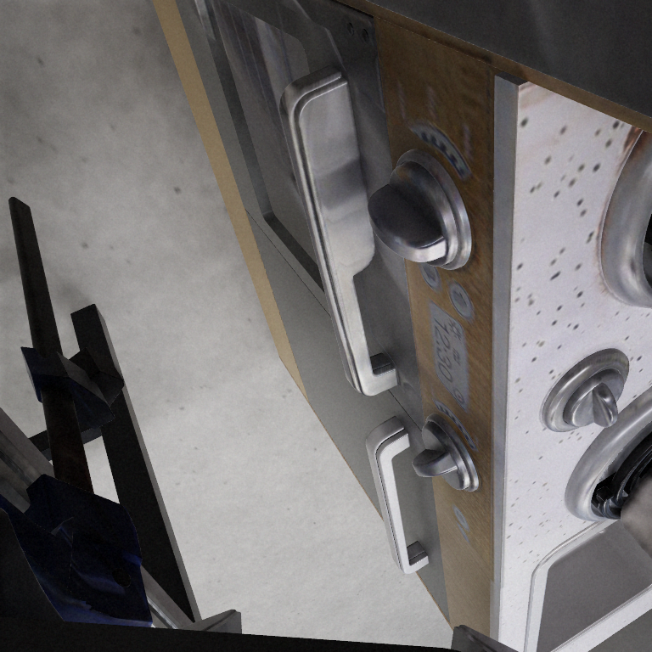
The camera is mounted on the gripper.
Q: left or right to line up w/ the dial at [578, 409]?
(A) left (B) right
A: B
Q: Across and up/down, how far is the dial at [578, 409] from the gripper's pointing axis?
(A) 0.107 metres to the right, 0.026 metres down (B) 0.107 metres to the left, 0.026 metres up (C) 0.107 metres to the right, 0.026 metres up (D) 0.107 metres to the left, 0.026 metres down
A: A
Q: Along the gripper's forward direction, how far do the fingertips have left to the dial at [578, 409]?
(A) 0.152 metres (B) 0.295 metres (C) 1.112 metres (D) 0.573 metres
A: A
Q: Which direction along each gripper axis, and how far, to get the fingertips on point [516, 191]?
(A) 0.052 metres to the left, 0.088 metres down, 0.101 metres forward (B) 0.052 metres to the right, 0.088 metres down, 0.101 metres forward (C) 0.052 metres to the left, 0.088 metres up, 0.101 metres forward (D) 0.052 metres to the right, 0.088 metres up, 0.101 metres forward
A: D
